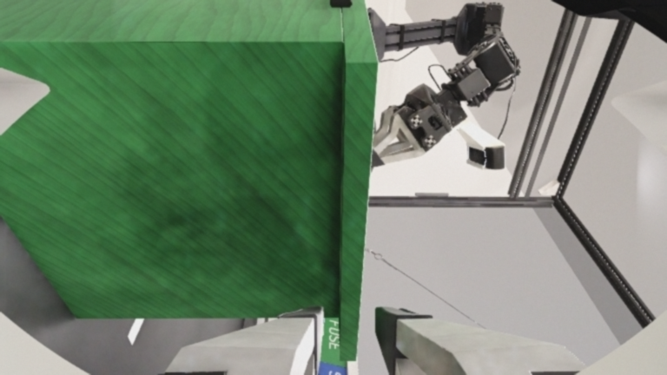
The spot at <167, 352> — how much sideways and how much up or down to line up? A rough figure will do. 0.12 m left and 0.08 m down.
How far does the arm still need to advance before the fingertips are even with the spot at <89, 291>? A rough figure will do. Still 0.01 m.
Please tell me the depth of the spot at <239, 281> as seen from the camera. A rough figure will do. Close to 0.16 m.
In the wrist view, how should the gripper be shifted to sit in line with the spot at <239, 281>? A rough figure will do. That's 0.04 m left and 0.02 m up.
what's the forward distance to the spot at <167, 352> from the fingertips along the gripper's pointing direction
A rough figure will do. 0.11 m more.
Please say if the spot at <89, 291> is on the left or right of the tool. For the spot at <89, 291>, it's left.
For pointing straight at the spot at <89, 291>, is the needed shift up or down in the camera frame? Move up in the image.
